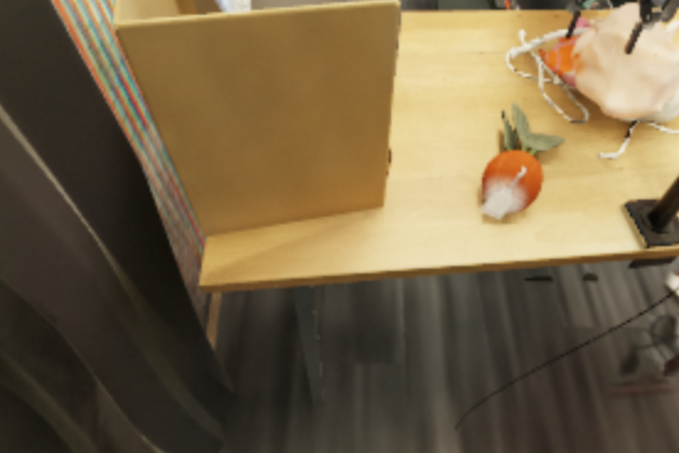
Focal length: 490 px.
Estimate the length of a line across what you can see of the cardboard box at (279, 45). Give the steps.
Real size ≈ 24.7 cm
Edges: (121, 45), (397, 45)
Apparent size = 397 - 121 = 276 px
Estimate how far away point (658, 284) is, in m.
1.645
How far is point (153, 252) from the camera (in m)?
0.813
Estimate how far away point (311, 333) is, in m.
0.929
